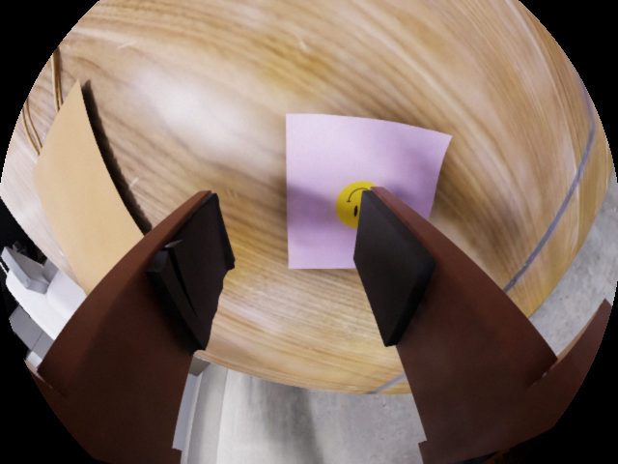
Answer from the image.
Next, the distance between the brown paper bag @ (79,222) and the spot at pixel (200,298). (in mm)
139 mm.
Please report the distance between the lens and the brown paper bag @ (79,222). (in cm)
8.6 cm.
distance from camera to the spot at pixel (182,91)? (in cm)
6.9 cm.
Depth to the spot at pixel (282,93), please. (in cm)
7.5 cm.
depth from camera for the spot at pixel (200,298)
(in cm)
4.3 cm.
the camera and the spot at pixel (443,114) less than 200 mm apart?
Yes.
